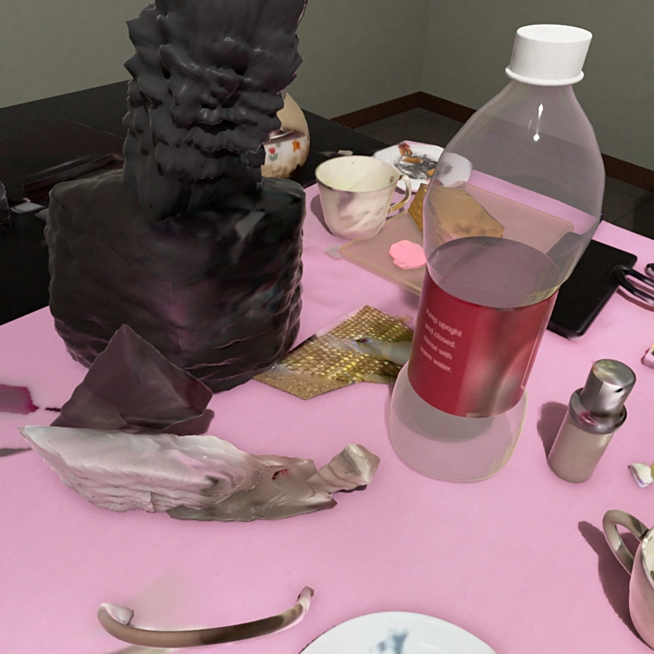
Query: Please compute the straight-line distance between the curved thin band at [115, 613] and the spot at [131, 71]. Use a full sentence.
Result: The real-world distance between the curved thin band at [115, 613] and the spot at [131, 71] is approximately 304 mm.
Query: Please compute the straight-line distance between the spot at [191, 385] and the gold textured scrap at [322, 363]. Use a full sentence.
Result: The real-world distance between the spot at [191, 385] and the gold textured scrap at [322, 363] is approximately 134 mm.
Query: Please compute the straight-line distance between the spot at [41, 125] and the big bottle at [478, 324]. Use a full sentence.
Result: The real-world distance between the spot at [41, 125] and the big bottle at [478, 324] is approximately 874 mm.
Query: Please compute the straight-line distance between the spot at [73, 152] and the spot at [206, 80]. Use a full sentence.
Result: The real-world distance between the spot at [73, 152] and the spot at [206, 80] is approximately 633 mm.
Query: Please compute the straight-line distance between the spot at [260, 310] and the spot at [559, 321]. Use a full sentence.
Result: The real-world distance between the spot at [260, 310] and the spot at [559, 321] is approximately 277 mm.
